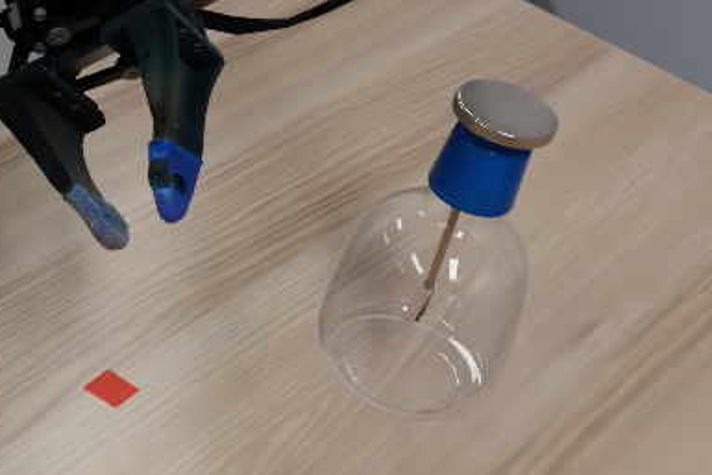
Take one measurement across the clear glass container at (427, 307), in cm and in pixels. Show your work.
Physical span ≈ 9.2 cm
Edge pixels: (333, 271), (517, 342)
Span in pixels = √((517 - 333)² + (342 - 271)²) = 197 px
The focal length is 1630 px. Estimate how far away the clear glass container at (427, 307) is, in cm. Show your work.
Distance = focal length × physical span / span in pixels = 1630 × 9.2 / 197 = 76.1 cm
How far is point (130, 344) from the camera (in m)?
0.79
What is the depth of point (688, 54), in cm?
218.7
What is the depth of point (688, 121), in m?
1.07
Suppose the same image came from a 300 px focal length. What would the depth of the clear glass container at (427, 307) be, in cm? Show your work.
Distance = focal length × physical span / span in pixels = 300 × 9.2 / 197 = 14.0 cm
